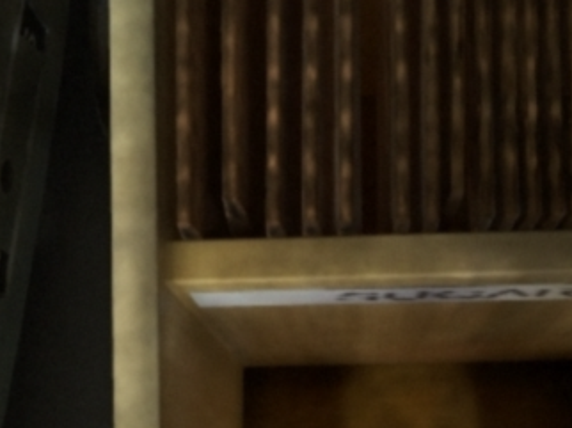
Input: Between point x=503, y=214 and point x=206, y=309, how much farther out is the latter? In centimetres, please. A rough figure will do. Leave out the unit.
Output: 3
Input: Determine whether point x=508, y=361 or point x=75, y=47 is closer to the camera.
Output: point x=508, y=361
Input: Can you tell if point x=109, y=260 is more than 40 cm away from the camera?
Output: no
Input: How far is point x=524, y=219 from where the picture was taken? In centimetres, please. A rough figure will do. Leave out the unit.
Output: 14
Input: Let me know whether point x=54, y=217 is farther from the camera than 10 cm.
Output: yes
Input: How far is point x=503, y=214 located from point x=109, y=260? In centimetres, please. A rough figure will do. Leave out the unit.
Output: 15
Input: How far do you reckon point x=524, y=219 is from point x=54, y=217? In centimetres, please. A rough figure will do. Leave out the unit.
Output: 17
